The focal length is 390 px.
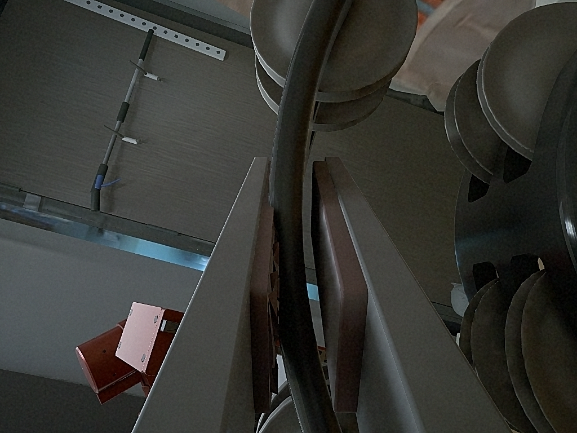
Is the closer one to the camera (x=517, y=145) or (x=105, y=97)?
(x=517, y=145)

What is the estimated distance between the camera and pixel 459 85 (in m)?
0.10

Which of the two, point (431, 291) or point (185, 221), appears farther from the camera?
point (431, 291)

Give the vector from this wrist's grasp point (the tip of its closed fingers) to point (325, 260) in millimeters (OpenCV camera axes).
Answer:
(4, 11, -36)

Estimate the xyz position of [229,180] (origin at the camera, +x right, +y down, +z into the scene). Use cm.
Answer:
(-25.3, -15.2, 167.0)

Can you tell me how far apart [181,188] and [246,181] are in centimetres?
161.3

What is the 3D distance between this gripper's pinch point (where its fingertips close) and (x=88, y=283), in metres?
1.48

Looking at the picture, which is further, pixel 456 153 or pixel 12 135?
pixel 12 135

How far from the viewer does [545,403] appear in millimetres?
64

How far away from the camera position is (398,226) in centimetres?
179.0

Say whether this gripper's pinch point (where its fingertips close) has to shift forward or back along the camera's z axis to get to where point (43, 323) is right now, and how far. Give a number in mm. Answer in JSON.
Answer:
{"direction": "forward", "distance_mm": 1224}

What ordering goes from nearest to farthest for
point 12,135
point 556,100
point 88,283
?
point 556,100 < point 88,283 < point 12,135

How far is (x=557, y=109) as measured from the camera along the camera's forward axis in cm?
7.3

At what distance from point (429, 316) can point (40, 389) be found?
60.94 inches

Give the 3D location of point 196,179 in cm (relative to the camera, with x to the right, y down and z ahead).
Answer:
(-38.4, -15.5, 164.4)

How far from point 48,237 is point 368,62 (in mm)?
1560

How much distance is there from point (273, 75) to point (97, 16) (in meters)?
1.96

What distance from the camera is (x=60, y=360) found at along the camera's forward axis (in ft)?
4.30

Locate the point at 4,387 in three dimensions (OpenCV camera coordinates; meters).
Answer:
(-0.890, 0.535, 1.228)

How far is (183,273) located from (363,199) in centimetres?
145.3

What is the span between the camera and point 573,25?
3.28 inches

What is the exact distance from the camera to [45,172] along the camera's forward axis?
5.031 ft

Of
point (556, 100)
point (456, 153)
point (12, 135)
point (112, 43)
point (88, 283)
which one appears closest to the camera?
point (556, 100)

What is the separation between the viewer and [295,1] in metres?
0.09

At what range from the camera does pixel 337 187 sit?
0.240ft

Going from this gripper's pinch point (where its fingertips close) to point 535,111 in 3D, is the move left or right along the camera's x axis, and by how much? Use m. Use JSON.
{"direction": "right", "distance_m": 0.048}

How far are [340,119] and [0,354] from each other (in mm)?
1589
